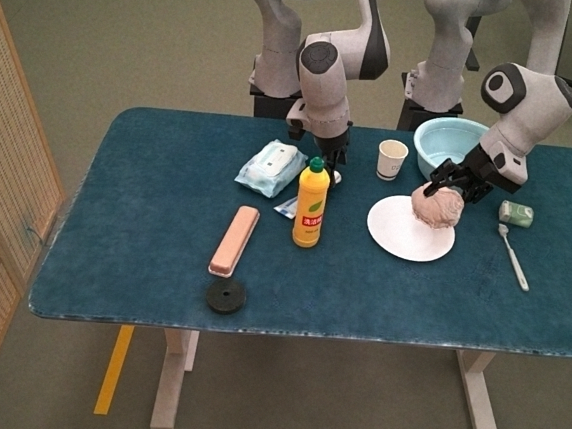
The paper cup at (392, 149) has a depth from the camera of 132.3 cm.
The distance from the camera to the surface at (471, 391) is 169.0 cm.
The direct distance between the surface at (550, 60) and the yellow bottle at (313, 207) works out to 58.0 cm.
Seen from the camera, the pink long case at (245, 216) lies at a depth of 116.5 cm.
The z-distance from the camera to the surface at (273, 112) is 158.7 cm.
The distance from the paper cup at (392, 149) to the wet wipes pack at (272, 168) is 33.6 cm.
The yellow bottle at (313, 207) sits 104.6 cm from the camera.
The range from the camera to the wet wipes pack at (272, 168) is 122.3 cm.
